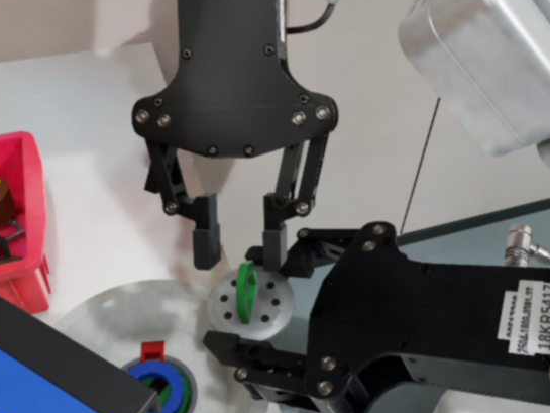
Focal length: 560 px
what depth is the point at (x=265, y=317) at
Report lengths in millimeters.
Answer: 269
In this image, which is closer: the point at (x=186, y=215) or the point at (x=68, y=139)?
Answer: point at (x=186, y=215)
So how far is the point at (x=68, y=139) from the point at (x=72, y=183) (millimeters)?
Answer: 78
The point at (x=126, y=146) is how far from the camera (millimeters)?
Answer: 649
Estimate the distance between the camera and the point at (x=474, y=219). Report lengths in millimeters.
Answer: 1423
